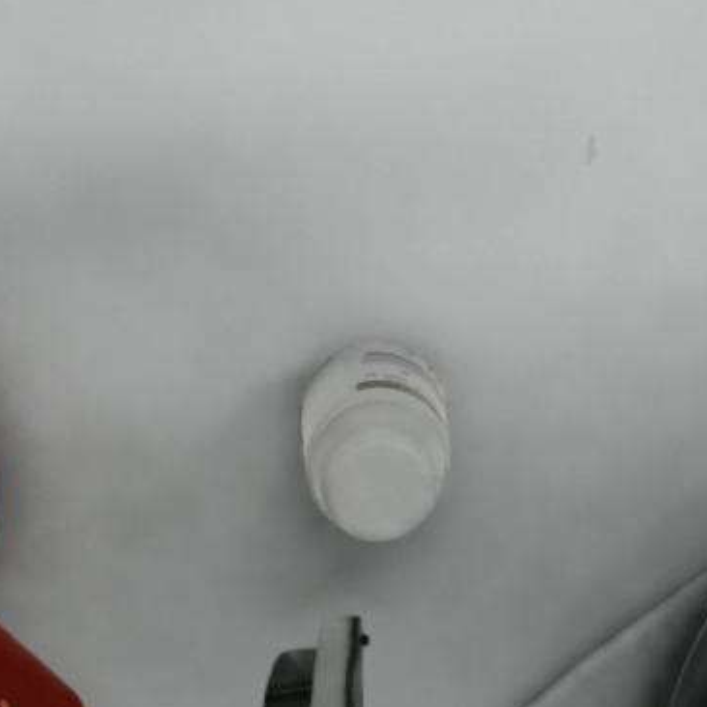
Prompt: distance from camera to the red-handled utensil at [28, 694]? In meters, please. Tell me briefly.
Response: About 0.217 metres.

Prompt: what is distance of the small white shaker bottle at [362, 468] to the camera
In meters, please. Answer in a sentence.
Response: The camera is 0.226 metres from the small white shaker bottle at [362, 468].

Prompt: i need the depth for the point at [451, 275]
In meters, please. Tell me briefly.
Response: Maybe 0.290 metres.

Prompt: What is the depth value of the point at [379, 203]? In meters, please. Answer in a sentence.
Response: It's roughly 0.287 metres from the lens.

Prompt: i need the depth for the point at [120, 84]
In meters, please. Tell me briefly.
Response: 0.282 metres from the camera.

